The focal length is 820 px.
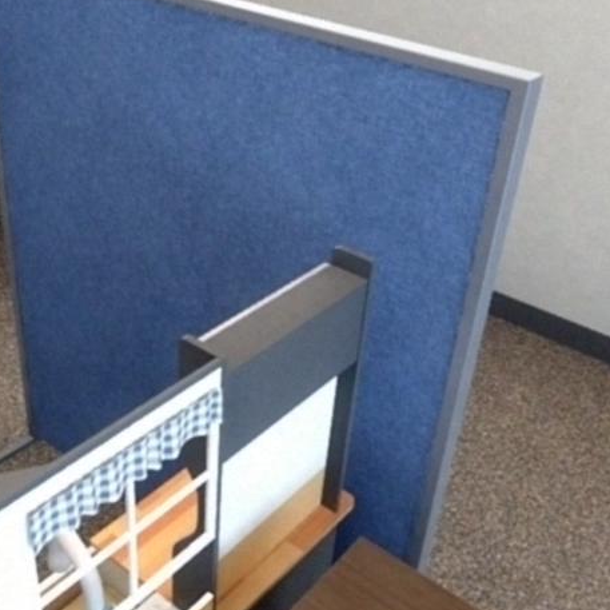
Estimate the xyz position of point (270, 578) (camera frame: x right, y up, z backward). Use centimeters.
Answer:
(-5.9, -45.1, -135.9)

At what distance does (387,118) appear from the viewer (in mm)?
1211

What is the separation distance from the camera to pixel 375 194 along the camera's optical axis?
1277 millimetres

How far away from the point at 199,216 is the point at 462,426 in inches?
53.11

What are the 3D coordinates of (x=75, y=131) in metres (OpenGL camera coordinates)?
(-0.474, 0.360, -1.668)

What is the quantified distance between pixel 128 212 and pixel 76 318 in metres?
0.400

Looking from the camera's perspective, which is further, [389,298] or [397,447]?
[397,447]

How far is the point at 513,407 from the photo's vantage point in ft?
8.761

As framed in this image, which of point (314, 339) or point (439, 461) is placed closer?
point (314, 339)

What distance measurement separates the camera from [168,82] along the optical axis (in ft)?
4.764

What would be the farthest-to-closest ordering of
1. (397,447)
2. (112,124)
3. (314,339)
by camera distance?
1. (112,124)
2. (397,447)
3. (314,339)

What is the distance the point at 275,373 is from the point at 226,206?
47.7 cm

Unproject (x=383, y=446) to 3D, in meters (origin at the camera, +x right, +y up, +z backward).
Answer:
(0.140, -0.253, -1.483)

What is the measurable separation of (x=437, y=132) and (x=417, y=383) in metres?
0.429

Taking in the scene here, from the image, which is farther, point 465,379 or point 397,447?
point 397,447

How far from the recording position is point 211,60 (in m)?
1.372

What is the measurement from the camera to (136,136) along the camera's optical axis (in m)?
1.560

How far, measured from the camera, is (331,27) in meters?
1.223

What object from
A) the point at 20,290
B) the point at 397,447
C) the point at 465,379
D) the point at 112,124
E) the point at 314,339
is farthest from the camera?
the point at 20,290

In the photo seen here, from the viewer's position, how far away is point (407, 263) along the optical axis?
4.241 feet

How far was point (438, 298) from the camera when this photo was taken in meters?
1.283

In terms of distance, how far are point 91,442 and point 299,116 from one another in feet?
2.228

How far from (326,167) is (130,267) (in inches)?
23.71
